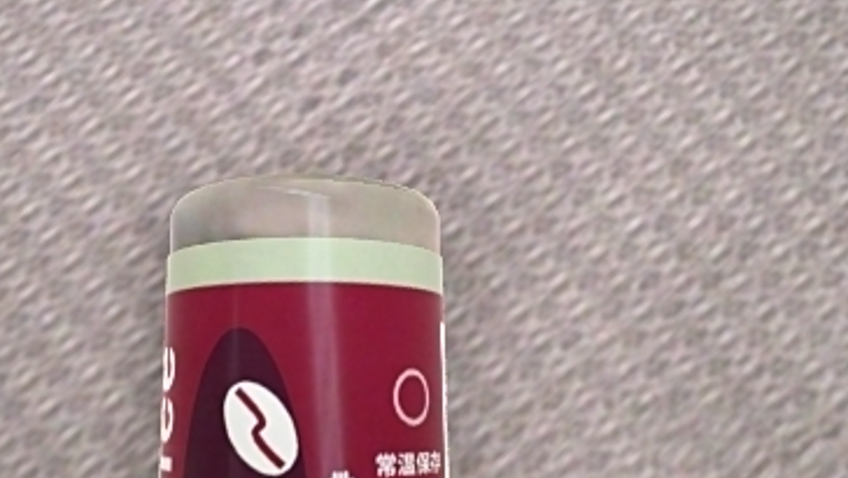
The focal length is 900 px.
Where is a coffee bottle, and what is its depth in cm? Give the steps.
Position in the image: (318, 360)
Edges: (161, 465), (449, 465)
Span in the image = 449 − 161 = 288 px
Real span ≈ 5.0 cm
Depth = focal length × real span / span in the image = 900 × 5.0 / 288 = 15.6 cm
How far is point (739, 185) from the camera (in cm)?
20.9
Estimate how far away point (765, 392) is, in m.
0.20
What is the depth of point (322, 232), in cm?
15.3
